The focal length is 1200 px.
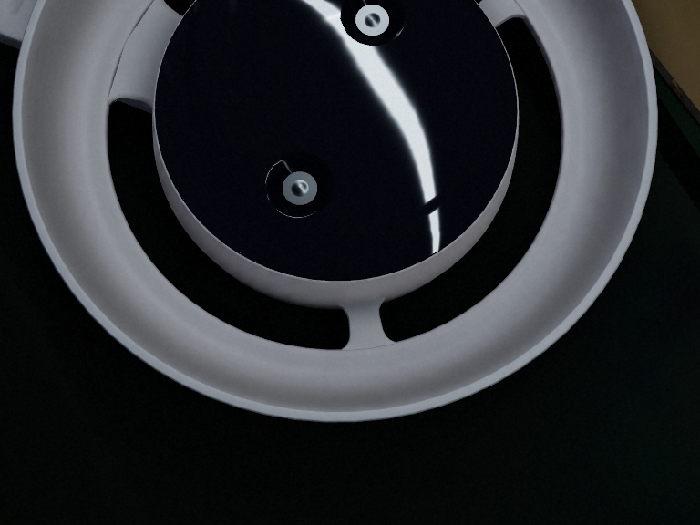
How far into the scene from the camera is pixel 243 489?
28.5 cm

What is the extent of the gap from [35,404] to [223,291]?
53 millimetres

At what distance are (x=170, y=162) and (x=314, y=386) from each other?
0.061 meters

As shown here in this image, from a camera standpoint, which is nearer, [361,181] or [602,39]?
[361,181]

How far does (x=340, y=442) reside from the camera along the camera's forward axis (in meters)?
0.288

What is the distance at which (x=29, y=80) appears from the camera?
0.276m

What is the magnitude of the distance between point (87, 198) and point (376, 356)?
78 mm

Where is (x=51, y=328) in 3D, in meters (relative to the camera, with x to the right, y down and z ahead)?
(-0.073, 0.016, 0.293)

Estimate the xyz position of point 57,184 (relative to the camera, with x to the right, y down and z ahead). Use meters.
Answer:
(-0.069, -0.018, 0.280)

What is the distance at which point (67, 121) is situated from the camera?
0.287m

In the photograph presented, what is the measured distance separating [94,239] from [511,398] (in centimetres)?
10.7

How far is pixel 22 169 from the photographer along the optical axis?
0.268m

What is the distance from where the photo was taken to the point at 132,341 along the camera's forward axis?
0.852 feet

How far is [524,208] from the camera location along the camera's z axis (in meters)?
0.304

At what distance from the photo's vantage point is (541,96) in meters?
0.311

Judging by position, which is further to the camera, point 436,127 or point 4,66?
point 4,66

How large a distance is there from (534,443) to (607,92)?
87 mm

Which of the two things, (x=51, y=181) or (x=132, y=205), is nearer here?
(x=51, y=181)

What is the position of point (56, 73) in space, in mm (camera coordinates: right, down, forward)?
(-70, -45, 286)

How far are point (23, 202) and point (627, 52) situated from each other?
153mm

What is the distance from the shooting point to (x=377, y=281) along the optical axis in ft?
0.886
